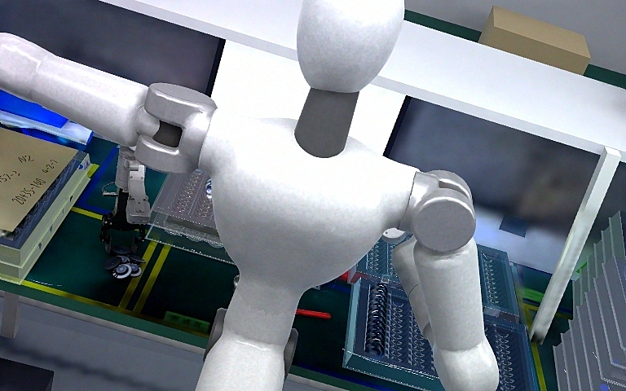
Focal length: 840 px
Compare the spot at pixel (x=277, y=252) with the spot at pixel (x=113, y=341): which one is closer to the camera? The spot at pixel (x=277, y=252).
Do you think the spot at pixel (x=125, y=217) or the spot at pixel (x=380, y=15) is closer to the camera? The spot at pixel (x=380, y=15).
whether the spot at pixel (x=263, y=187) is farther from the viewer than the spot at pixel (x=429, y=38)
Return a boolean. False
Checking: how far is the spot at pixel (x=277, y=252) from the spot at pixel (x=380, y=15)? 0.39 m.
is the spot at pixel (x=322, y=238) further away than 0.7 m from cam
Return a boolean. True
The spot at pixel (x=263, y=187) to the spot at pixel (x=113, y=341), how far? 1.54 m.
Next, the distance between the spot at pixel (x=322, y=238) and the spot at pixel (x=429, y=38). 0.79 m.
